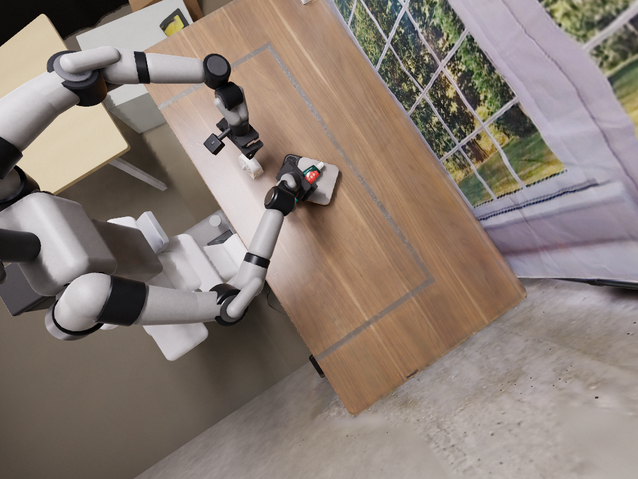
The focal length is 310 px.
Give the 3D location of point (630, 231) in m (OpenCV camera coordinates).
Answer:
(0.656, -0.016, 0.658)

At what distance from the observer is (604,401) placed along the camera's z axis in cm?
58.5

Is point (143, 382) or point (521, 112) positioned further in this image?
point (143, 382)

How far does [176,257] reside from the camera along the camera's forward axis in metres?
1.172

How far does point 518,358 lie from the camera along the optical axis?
0.832m

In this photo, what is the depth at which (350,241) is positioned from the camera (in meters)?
1.092

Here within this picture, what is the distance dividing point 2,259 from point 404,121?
1141mm

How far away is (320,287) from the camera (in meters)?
1.076

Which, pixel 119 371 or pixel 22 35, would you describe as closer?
pixel 22 35

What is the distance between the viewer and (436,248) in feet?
3.596

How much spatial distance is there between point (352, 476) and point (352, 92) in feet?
3.904

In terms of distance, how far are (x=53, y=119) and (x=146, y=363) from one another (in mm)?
1671

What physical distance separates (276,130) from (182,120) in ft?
1.111

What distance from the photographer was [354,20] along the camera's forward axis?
1.110 m

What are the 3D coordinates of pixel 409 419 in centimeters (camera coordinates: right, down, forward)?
(25.0, 49.8, 86.6)

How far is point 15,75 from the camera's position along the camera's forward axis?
1381 millimetres

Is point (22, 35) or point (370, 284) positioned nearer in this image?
point (370, 284)
